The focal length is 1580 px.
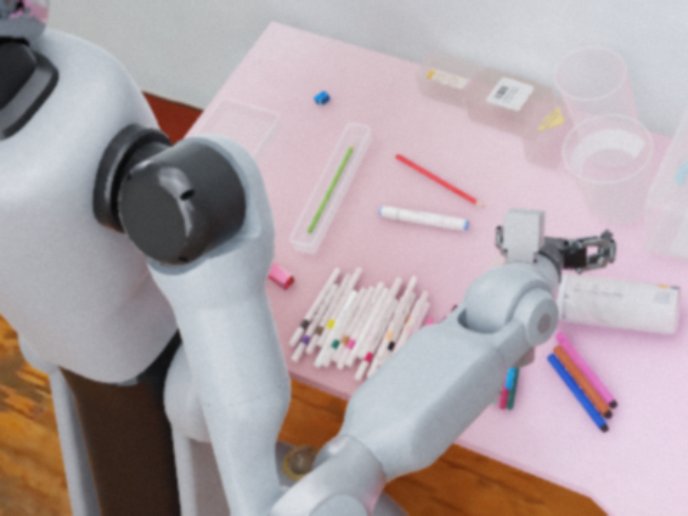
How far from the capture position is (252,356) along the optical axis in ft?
4.795

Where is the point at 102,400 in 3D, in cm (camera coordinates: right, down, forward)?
(-27.4, 16.2, 179.6)

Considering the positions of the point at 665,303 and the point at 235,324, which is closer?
the point at 235,324

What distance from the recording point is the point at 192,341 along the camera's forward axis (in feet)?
4.805

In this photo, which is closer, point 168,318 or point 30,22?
point 30,22

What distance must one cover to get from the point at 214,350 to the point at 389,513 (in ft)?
2.773

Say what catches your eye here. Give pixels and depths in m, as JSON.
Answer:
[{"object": "slim clear pencil case", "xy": [346, 179], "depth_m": 2.267}, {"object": "white tube", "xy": [629, 298], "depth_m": 1.998}, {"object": "clear container", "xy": [615, 154], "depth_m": 2.165}]

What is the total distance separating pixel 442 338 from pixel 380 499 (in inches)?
25.76

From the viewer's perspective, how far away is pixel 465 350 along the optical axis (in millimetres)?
1630

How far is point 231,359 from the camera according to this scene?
1456mm

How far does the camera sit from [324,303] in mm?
2157

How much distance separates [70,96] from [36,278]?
18.8cm

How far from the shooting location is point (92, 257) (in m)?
1.513

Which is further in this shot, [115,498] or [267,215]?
[115,498]

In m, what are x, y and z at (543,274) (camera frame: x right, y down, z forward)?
(0.221, 0.018, 1.743)

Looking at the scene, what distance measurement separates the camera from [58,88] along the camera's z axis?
1459 millimetres

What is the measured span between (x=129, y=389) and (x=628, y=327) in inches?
25.95

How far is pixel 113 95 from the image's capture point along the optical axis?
4.792 ft
